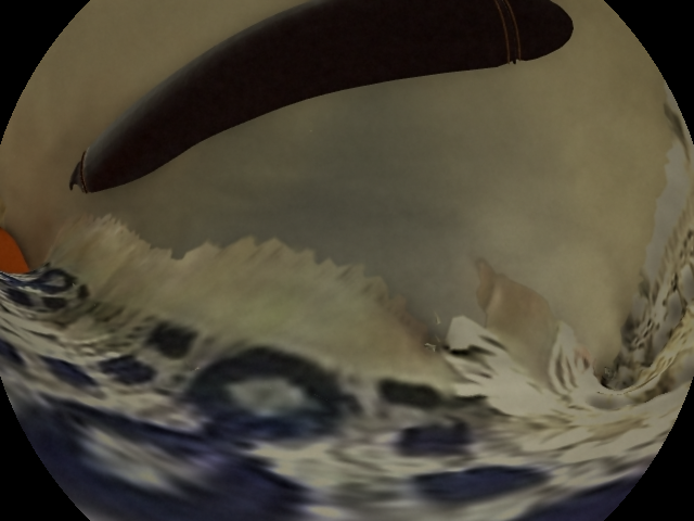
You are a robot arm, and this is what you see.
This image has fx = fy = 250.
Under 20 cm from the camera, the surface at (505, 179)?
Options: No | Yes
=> Yes
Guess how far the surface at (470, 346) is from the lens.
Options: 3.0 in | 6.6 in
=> 3.0 in
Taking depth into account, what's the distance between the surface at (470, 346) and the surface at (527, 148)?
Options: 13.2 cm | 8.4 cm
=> 8.4 cm
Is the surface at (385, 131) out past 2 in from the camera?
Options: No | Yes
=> Yes
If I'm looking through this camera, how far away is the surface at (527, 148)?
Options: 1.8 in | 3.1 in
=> 3.1 in
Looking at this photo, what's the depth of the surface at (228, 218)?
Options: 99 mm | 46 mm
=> 99 mm
